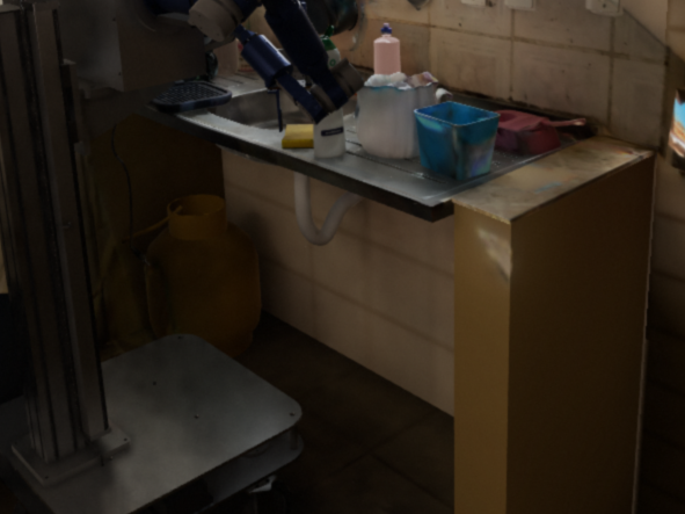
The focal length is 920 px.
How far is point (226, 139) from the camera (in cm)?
213.2
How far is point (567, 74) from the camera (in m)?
2.01
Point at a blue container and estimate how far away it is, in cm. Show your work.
Location: (468, 136)
Edge pixels: (417, 133), (493, 148)
Span in the image = √((493 − 417)² + (148 − 133)²) = 77 px
True span ≈ 15.4 cm
Distance = focal length × true span ÷ span in the image = 920 × 15.4 ÷ 77 = 184.0 cm
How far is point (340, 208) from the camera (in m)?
2.55
